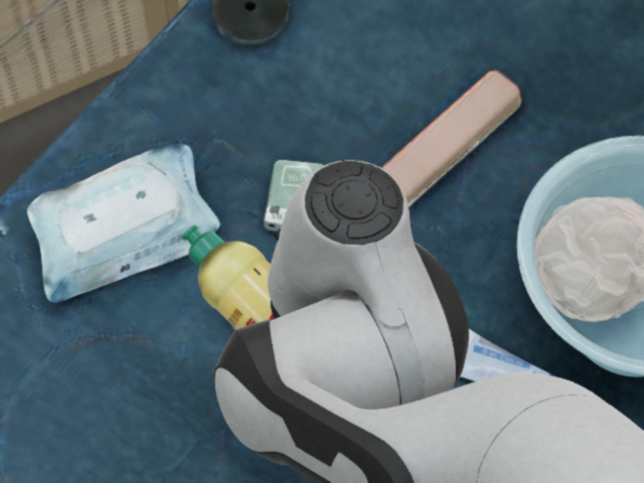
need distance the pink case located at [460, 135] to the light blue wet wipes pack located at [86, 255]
0.4 m
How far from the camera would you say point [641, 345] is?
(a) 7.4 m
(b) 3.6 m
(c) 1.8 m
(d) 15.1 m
c
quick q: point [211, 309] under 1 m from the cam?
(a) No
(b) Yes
a
